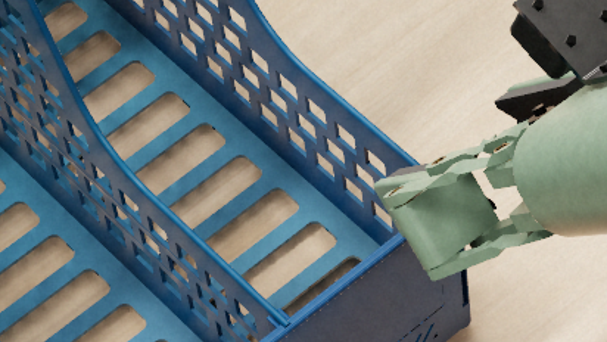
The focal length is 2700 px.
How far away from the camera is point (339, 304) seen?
100.0 centimetres

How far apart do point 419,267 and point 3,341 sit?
0.19 m

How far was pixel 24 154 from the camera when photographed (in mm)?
1131

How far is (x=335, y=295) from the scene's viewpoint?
994 millimetres

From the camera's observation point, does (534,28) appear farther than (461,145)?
No

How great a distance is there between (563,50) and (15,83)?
0.29 meters

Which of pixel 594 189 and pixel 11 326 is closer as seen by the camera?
pixel 594 189

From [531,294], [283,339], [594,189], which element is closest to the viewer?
[594,189]

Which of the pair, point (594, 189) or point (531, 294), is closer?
point (594, 189)

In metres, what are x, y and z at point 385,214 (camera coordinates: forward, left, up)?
(1.121, -0.034, -0.018)

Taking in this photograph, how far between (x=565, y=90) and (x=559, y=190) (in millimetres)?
114

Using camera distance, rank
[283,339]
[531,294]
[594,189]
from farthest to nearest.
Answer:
[531,294], [283,339], [594,189]

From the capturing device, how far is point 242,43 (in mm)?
1090

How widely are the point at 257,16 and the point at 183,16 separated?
0.249ft

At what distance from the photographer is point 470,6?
3.876 feet

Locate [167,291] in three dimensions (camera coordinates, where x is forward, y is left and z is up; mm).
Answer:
(1084, 55, -48)

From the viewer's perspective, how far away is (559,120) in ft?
2.78

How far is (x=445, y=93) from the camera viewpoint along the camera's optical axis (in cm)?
115.5

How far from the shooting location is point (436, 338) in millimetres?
1073

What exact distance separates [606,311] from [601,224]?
25.4 centimetres

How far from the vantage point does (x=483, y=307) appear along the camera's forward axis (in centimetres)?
109.0

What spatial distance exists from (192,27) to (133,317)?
5.98 inches

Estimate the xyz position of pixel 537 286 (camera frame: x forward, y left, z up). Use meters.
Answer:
(1.093, -0.095, -0.047)
